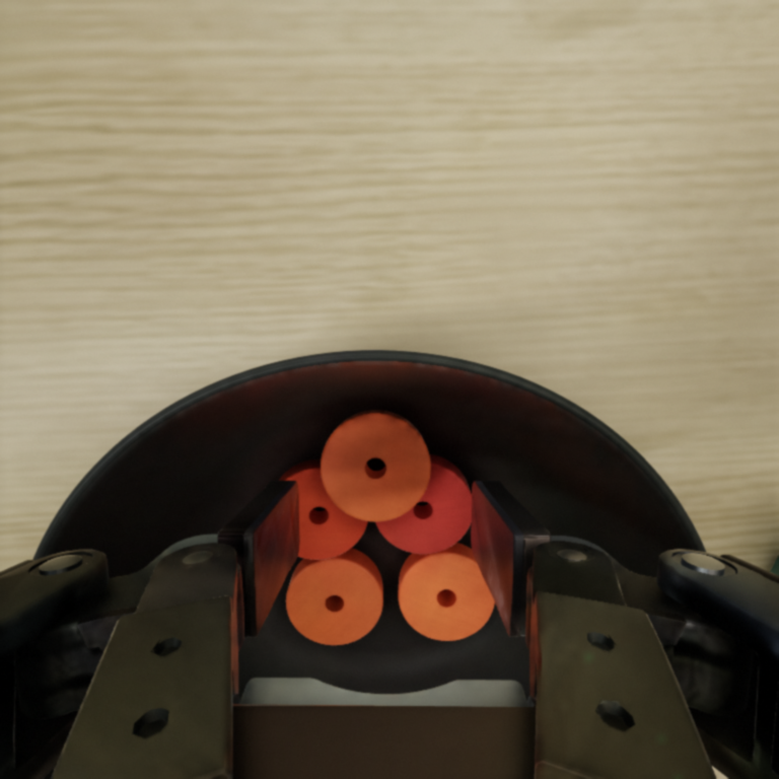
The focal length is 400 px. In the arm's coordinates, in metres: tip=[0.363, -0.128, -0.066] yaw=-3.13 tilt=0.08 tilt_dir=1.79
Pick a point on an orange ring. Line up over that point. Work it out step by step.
Orange ring: pixel (367, 500)
Going straight down, the gripper lands at: (385, 488)
Offset right in the picture ≈ -0.005 m
Offset up in the picture ≈ -0.004 m
Picture right, in the arm's axes = (cos(yaw), sin(yaw)) = (cos(-3.13), sin(-3.13)) = (-1.000, -0.012)
Picture up, in the arm's axes = (-sin(yaw), cos(yaw)) = (0.012, -1.000)
Move = offset right × picture right + offset up × picture up = -0.005 × (-1.000, -0.012) + (-0.004) × (0.012, -1.000) = (0.005, 0.004) m
Target = tip + move = (0.363, -0.128) + (0.005, 0.004) = (0.368, -0.124) m
Distance to move = √(0.005² + 0.004²) = 0.006 m
Lined up before the move (within 0.02 m)? 0.006 < 0.02, so yes
